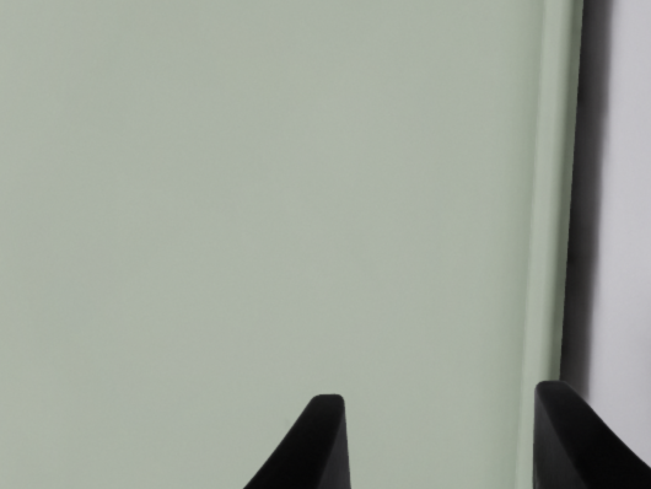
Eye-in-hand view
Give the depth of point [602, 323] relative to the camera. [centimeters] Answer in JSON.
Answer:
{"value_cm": 18.3}
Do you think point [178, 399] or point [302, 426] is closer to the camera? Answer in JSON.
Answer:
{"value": "point [302, 426]"}
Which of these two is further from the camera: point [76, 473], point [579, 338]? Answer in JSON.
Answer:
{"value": "point [76, 473]"}
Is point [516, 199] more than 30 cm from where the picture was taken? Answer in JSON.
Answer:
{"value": false}
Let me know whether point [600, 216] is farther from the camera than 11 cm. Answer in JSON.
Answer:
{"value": true}
